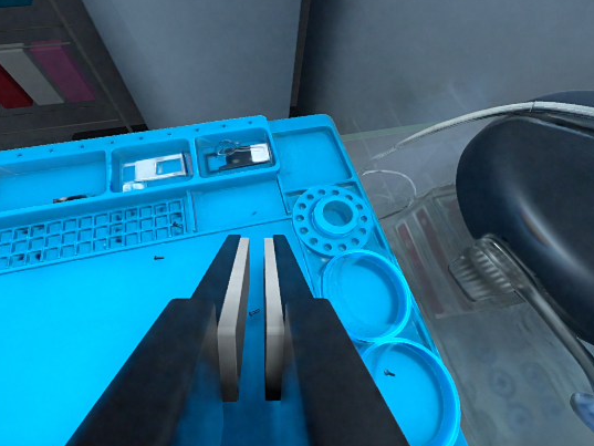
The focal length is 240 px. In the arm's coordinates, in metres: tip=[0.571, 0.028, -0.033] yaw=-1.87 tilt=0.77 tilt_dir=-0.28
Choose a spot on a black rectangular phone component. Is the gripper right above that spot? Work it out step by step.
Black rectangular phone component: at (252, 156)
Where the gripper would land: (258, 278)
Gap right in the picture ≈ -0.004 m
Gap up in the picture ≈ 0.070 m
Picture right, in the arm's axes = (cos(yaw), sin(yaw)) = (cos(-1.87), sin(-1.87)) = (-0.295, -0.956)
Picture up, in the arm's axes = (-sin(yaw), cos(yaw)) = (0.956, -0.295)
Move = gap right × picture right + gap up × picture up = -0.004 × (-0.295, -0.956) + 0.070 × (0.956, -0.295) = (0.068, -0.017) m
Goal = tip + move = (0.571, 0.028) + (0.068, -0.017) = (0.639, 0.011) m
Distance to move = √(0.068² + (-0.017)²) = 0.070 m
Lined up (within 0.02 m)? 0.070 ≥ 0.02, so no
